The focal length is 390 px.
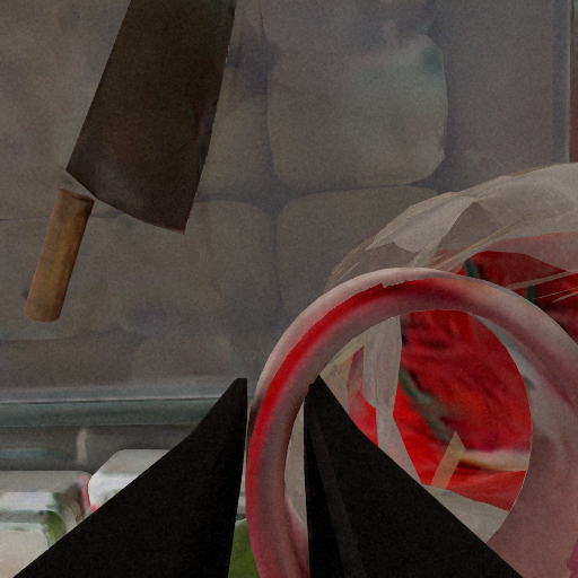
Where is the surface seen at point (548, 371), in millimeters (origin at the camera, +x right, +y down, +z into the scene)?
(70, 22, 106)

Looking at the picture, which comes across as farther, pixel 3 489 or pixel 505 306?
pixel 3 489

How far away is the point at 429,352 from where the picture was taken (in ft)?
0.662

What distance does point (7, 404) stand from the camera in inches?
14.83

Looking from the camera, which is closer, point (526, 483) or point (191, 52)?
point (526, 483)

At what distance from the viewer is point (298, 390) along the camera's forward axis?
0.098 meters

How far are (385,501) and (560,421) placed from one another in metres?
0.081

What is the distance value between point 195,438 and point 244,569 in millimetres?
262

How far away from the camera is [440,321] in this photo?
0.666 ft

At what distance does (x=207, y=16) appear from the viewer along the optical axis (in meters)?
0.313

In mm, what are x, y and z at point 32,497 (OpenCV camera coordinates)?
(-230, 186, 353)

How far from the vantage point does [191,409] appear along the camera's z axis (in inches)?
13.94

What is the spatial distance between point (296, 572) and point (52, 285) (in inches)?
12.73

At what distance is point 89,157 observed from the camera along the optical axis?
0.338 m

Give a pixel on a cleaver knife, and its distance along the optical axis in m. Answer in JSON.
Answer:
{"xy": [145, 154], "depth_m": 0.332}

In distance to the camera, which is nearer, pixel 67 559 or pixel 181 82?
pixel 67 559

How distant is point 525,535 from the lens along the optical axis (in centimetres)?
10.7

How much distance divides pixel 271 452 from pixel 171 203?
0.924 feet
